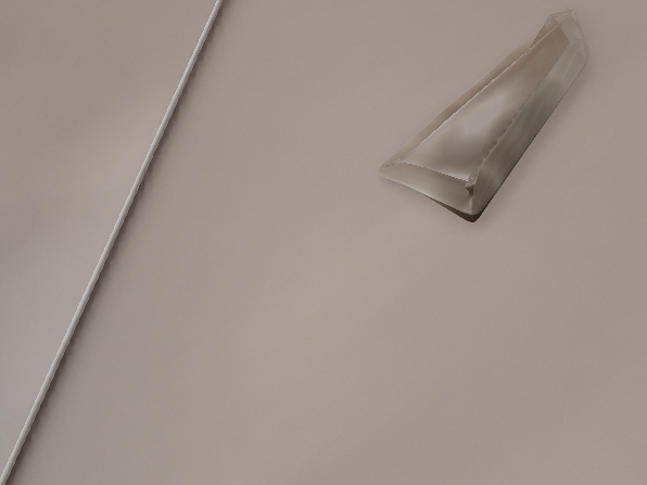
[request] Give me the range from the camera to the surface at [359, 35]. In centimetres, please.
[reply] 27.6 cm
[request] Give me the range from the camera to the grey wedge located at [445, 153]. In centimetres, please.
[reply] 25.0 cm
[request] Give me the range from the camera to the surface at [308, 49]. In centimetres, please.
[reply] 27.5 cm
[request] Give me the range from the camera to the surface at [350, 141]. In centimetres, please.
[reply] 26.2 cm
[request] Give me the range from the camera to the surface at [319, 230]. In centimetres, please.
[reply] 25.2 cm
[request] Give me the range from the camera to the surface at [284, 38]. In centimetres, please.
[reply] 27.7 cm
